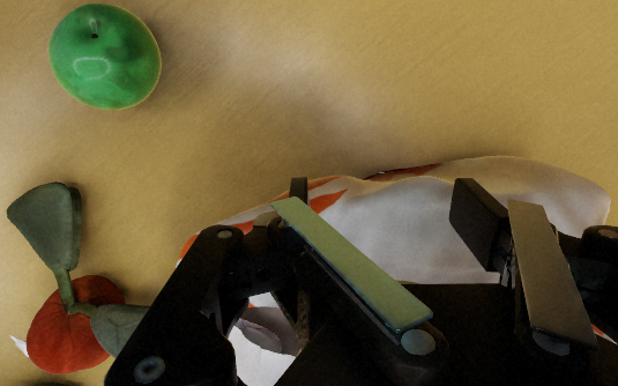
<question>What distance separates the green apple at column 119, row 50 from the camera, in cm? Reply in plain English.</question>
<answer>Looking through the camera, the green apple at column 119, row 50 is about 26.6cm away.</answer>
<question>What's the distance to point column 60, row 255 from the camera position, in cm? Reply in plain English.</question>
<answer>Along the camera's viewing axis, point column 60, row 255 is 33.0cm out.</answer>
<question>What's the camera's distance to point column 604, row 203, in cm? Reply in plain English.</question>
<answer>From the lens, point column 604, row 203 is about 27.9cm away.</answer>
